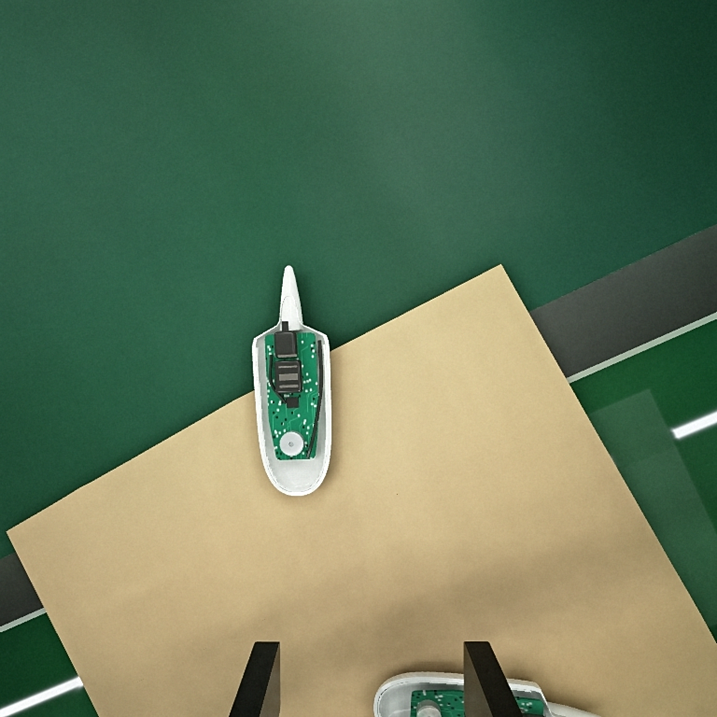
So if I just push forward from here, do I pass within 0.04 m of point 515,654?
No

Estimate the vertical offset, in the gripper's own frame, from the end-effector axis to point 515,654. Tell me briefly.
You'd move 0.048 m down.

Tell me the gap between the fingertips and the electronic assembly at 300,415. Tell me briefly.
Close to 0.102 m.

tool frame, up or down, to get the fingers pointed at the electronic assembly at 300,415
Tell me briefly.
The gripper should go up.

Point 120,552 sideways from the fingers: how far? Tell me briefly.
Roughly 0.133 m to the left for point 120,552.

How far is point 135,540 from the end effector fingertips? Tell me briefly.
Around 0.149 m to point 135,540.

